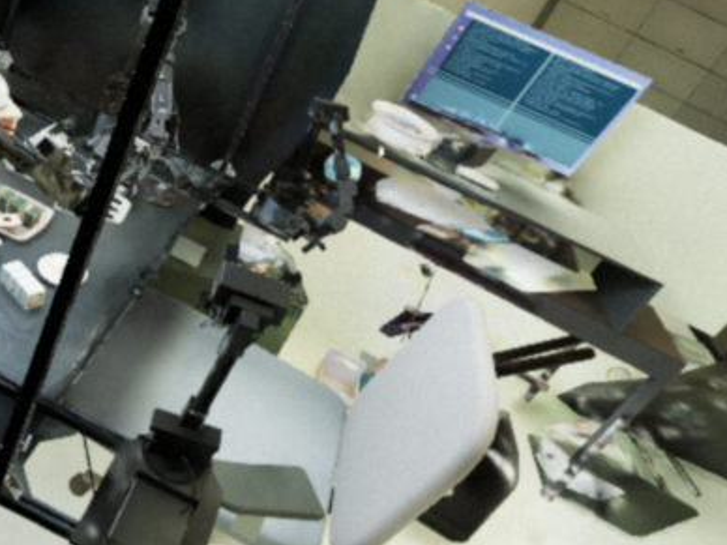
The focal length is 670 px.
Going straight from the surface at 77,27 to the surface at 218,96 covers 0.5 m.
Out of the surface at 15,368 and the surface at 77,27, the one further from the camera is the surface at 77,27.
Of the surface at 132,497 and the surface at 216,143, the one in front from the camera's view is the surface at 132,497.
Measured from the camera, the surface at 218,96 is 1.8 m away.
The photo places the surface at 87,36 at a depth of 1.8 m.
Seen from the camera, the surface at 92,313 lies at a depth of 1.2 m.
